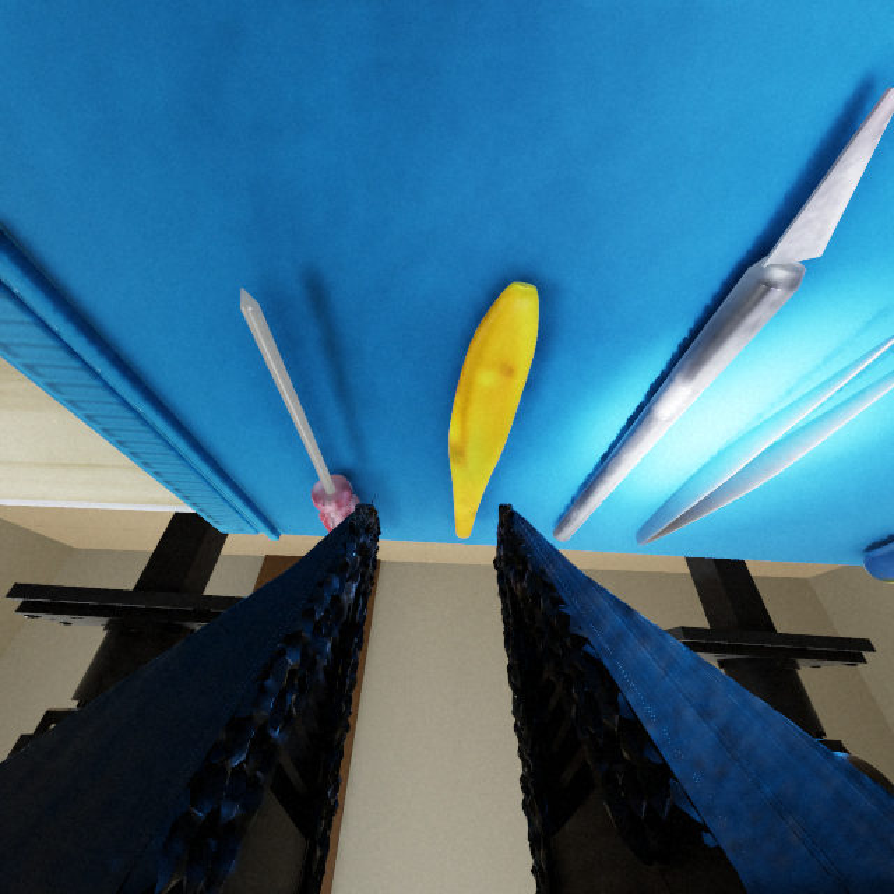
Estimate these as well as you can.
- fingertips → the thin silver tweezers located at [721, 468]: 8.7 centimeters.
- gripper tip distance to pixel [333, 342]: 5.5 centimeters.
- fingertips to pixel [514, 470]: 3.5 centimeters.
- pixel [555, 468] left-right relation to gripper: Right.
